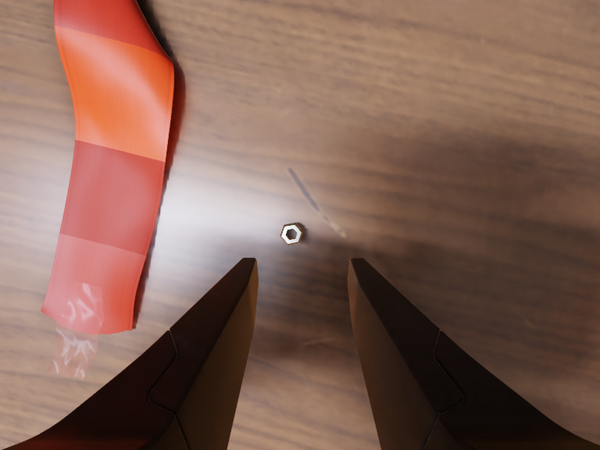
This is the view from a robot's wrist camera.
- What is the range offset of the point at (428, 101) behind the point at (366, 345)?
- 5.2 centimeters
- For this image, is the hex nut located at (285, 226) less than 7 centimeters away from the camera?
- nope
- Compute the depth of the red ribbon located at (130, 191) in camera coordinates.
- 12.9 centimeters
- How far is the point at (406, 43) from where the picture was taken?
- 12.5 centimeters
- Under 7.6 centimeters from the camera, the point at (224, 180)?
- nope
- Estimate the distance from the camera to the point at (119, 186).
- 12.9 centimeters
- Camera-to-point at (505, 80) range?
- 12.5 centimeters
- Find the depth of the point at (23, 179).
- 13.0 centimeters
